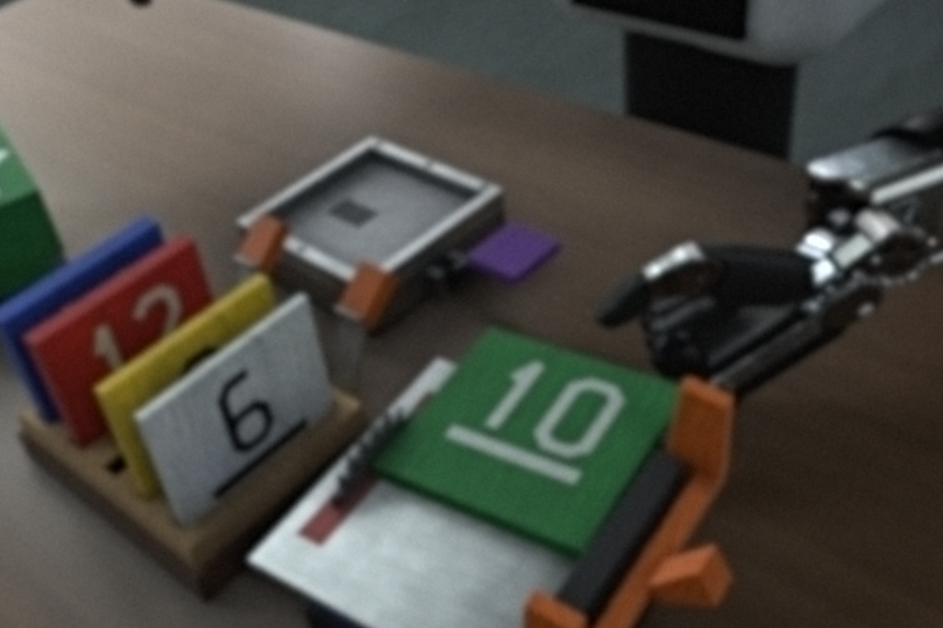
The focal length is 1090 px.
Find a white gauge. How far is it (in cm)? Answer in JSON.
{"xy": [196, 422], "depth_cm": 55.4}
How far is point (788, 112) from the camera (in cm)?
93.1
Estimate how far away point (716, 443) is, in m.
0.47
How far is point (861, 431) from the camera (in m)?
0.61
